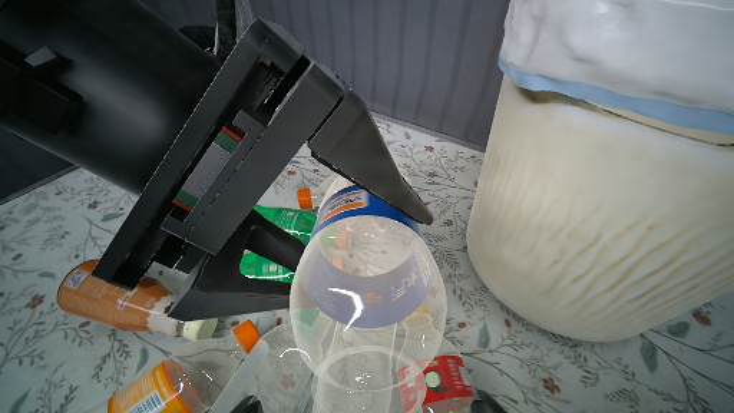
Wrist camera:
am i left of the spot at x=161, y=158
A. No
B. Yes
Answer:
A
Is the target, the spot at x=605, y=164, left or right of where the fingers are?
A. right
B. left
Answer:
A
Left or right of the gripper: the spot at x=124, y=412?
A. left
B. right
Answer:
A
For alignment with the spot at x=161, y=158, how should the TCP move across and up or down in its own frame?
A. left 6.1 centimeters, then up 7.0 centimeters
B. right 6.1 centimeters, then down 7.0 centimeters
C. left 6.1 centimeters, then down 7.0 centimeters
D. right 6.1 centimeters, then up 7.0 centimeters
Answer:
A
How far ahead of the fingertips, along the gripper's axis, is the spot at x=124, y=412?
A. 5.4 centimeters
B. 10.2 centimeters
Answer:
B
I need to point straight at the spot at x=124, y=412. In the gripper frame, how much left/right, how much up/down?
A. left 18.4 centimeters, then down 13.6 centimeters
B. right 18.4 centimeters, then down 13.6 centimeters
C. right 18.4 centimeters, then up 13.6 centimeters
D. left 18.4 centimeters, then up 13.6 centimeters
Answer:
A
